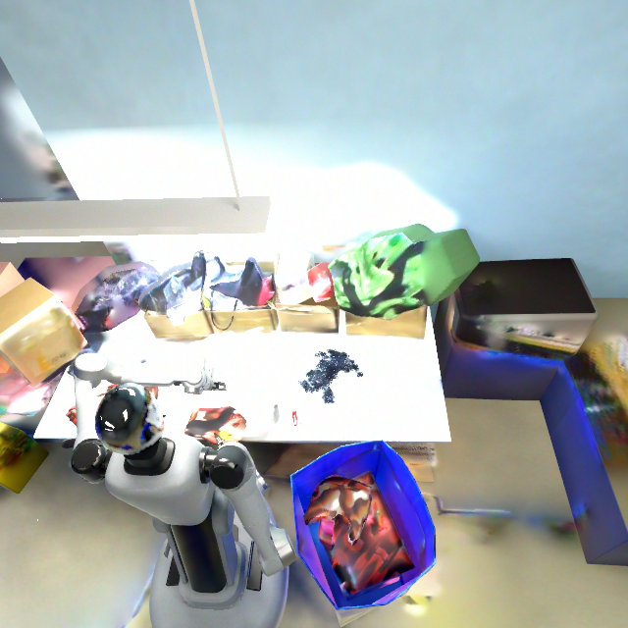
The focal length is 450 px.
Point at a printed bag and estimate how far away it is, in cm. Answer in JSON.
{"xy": [206, 421], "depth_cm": 199.5}
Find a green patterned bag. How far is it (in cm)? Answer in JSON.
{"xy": [370, 273], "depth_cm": 206.0}
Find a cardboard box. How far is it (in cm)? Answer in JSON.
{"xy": [192, 323], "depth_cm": 226.9}
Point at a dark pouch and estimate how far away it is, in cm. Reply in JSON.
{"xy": [256, 286], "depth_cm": 222.0}
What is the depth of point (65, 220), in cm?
137.5
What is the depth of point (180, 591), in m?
1.770
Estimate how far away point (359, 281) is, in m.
2.065
